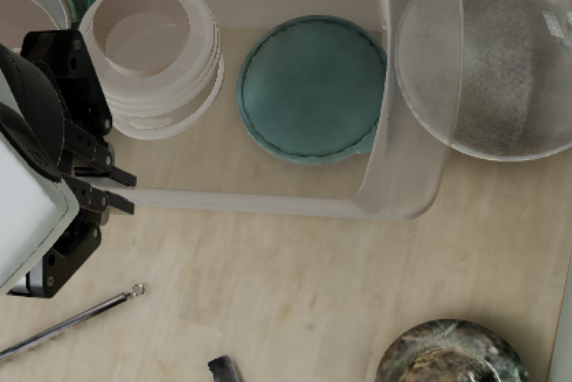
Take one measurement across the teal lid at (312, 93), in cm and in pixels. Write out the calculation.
Real span ≈ 11.2 cm
Endpoints: (312, 15), (312, 165)
Span in pixels = 165 - 15 = 150 px
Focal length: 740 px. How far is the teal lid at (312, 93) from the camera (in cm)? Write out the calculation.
Depth = focal length · real span / span in pixels = 740 · 11.2 / 150 = 55.3 cm
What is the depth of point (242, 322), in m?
0.52
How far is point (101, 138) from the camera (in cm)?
39.5
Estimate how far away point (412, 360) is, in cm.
47.6
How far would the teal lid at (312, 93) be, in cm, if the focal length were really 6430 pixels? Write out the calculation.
Depth = focal length · real span / span in pixels = 6430 · 11.2 / 150 = 480.1 cm
